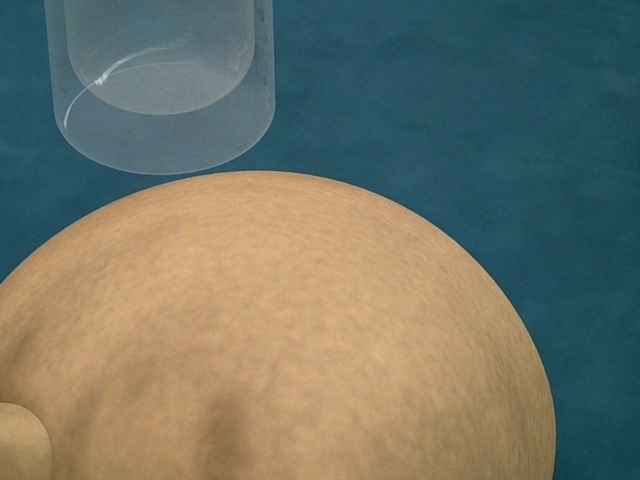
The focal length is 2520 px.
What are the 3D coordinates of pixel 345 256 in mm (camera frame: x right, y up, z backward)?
(5, -3, -486)

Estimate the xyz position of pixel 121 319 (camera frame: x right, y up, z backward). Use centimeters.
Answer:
(-3.8, -1.5, -48.0)

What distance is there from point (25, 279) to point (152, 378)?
0.065 m

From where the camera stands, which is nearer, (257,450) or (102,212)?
(257,450)

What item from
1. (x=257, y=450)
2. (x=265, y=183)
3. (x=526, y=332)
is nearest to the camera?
(x=257, y=450)

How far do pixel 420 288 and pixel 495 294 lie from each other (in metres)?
0.050

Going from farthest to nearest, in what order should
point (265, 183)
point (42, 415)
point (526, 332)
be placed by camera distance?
point (526, 332)
point (265, 183)
point (42, 415)

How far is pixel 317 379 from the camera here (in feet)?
1.500

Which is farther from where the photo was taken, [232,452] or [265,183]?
[265,183]

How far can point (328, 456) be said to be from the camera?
1.477 feet

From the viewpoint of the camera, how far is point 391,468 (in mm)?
457

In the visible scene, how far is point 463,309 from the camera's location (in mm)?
505

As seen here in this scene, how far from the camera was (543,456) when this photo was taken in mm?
545

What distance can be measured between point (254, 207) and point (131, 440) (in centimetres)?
6.0

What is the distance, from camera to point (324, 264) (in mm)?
481

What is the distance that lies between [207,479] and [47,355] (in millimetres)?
54

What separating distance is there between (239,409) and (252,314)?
2.1cm

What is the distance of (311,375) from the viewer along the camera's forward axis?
1.501 ft

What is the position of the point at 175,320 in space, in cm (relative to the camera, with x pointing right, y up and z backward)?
(-2.7, -1.5, -47.1)

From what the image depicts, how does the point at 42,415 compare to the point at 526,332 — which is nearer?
the point at 42,415

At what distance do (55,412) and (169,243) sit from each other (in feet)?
0.132

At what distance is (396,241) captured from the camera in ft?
1.659

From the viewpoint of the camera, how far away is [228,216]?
0.497 m
